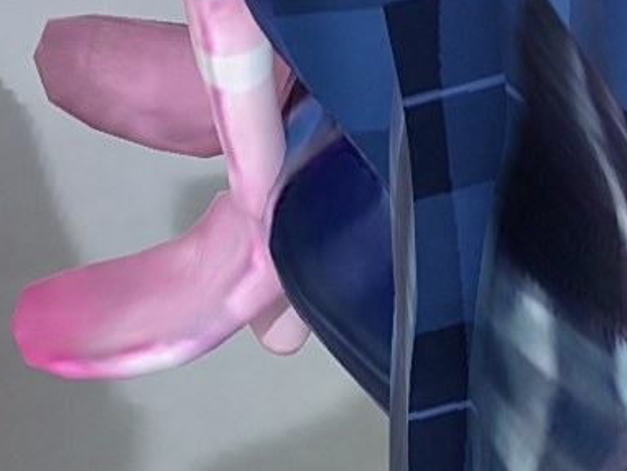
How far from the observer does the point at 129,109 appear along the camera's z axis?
4.245 ft

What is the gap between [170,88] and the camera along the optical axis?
129.5 cm

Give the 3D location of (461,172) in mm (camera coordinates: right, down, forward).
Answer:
(40, -17, 980)

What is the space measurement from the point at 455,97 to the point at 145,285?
1.129 ft

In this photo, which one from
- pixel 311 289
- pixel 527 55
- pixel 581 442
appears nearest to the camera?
pixel 527 55

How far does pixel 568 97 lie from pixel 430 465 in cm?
17.6

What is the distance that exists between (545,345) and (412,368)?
49 mm

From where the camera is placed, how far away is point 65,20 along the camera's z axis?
130.6 cm

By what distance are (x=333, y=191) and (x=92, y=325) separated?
11.5 centimetres

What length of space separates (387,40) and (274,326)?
272mm

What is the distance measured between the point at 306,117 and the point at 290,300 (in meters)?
0.068

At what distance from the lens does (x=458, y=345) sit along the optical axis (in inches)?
40.65

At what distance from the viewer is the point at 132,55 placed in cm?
129.7

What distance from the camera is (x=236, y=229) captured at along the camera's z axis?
4.138ft

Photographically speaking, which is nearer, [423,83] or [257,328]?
[423,83]

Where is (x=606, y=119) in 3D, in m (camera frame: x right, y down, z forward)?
(0.074, -0.029, 0.914)

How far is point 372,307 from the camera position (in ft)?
4.014

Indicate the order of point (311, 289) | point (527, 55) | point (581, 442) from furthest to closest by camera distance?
point (311, 289) > point (581, 442) > point (527, 55)

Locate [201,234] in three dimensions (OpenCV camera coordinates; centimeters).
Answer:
(-4.0, 0.0, 128.1)

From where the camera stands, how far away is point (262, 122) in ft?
4.031

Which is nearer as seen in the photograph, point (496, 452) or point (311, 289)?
point (496, 452)

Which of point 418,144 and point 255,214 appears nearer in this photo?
point 418,144

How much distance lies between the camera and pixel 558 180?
959mm
